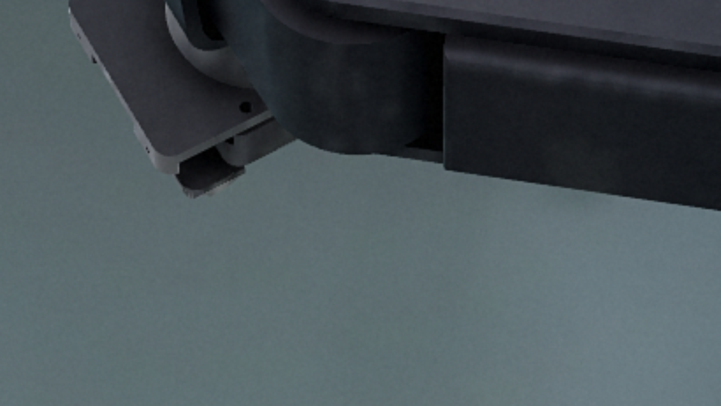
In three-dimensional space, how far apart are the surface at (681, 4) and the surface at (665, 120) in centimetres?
3.2
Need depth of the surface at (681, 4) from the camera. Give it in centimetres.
80.7
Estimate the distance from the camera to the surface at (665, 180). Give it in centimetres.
84.6
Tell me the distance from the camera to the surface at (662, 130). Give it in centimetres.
82.4
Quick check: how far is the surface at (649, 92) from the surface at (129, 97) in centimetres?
19.5
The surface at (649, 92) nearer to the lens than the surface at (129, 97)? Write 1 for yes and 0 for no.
1
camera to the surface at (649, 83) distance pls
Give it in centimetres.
80.7
